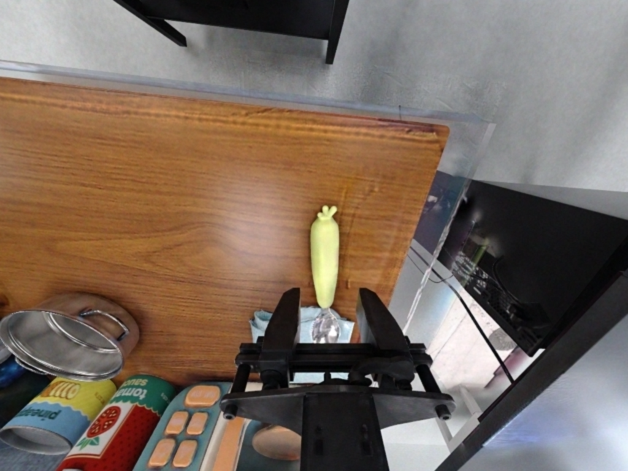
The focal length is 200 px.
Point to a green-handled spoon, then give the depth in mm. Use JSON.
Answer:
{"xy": [319, 253], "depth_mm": 159}

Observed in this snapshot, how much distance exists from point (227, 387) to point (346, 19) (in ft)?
3.084

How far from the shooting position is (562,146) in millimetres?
761

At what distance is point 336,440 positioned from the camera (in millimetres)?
70

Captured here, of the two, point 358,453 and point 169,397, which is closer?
point 358,453

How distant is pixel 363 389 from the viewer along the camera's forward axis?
0.084 meters

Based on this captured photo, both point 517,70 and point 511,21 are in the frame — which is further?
point 517,70

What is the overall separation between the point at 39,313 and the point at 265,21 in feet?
2.199

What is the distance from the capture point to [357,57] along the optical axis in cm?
64.4

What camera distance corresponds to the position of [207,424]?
215 millimetres

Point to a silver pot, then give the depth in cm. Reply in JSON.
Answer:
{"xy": [67, 344], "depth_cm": 21.5}

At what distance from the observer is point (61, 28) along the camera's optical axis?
2.009ft

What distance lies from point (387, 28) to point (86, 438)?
1.042 m

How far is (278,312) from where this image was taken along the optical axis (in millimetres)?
120

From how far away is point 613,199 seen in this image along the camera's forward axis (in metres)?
0.324

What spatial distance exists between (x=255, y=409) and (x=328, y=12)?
2.354ft

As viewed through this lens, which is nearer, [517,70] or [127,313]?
[127,313]

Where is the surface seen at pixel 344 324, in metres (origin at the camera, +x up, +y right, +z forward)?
(-0.092, 0.031, 0.205)

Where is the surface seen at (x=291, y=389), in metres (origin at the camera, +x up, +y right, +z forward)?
(-0.066, -0.010, 0.085)
